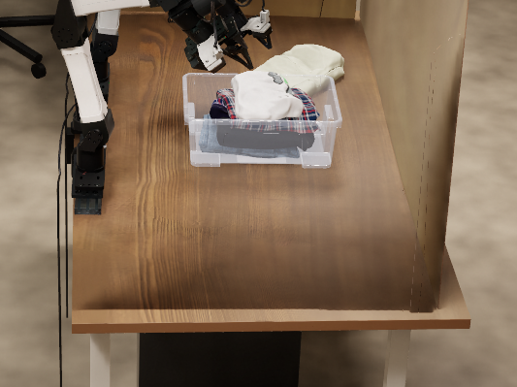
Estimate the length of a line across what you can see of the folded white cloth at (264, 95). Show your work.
Physical span ≈ 14.9 cm
Edge pixels: (234, 95), (294, 95)
Span in the image = 294 − 234 = 60 px
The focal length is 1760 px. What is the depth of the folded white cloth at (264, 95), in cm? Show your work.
Depth = focal length × physical span / span in the image = 1760 × 14.9 / 60 = 437.1 cm
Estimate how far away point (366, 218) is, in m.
4.195
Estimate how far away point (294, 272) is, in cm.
396.3
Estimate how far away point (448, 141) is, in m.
3.723
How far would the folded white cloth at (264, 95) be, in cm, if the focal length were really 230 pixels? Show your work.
Depth = focal length × physical span / span in the image = 230 × 14.9 / 60 = 57.1 cm
